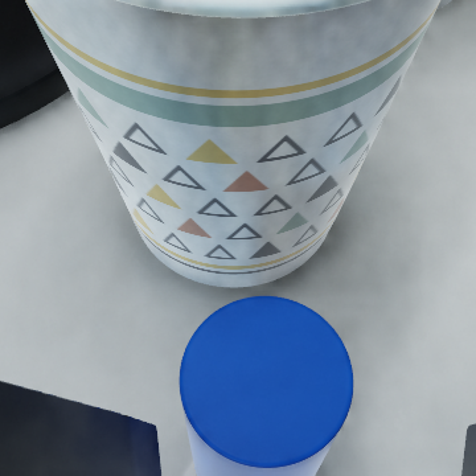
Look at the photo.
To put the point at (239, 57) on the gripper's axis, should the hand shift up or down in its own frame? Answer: up
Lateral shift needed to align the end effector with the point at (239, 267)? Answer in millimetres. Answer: left: 17 millimetres
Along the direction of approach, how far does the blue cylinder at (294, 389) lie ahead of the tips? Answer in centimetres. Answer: 0.9 centimetres
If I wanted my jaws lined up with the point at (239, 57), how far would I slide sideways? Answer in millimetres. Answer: left: 10 millimetres
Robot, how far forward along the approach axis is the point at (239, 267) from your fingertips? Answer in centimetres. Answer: 7.0 centimetres
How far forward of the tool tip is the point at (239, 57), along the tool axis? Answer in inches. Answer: 0.4 inches
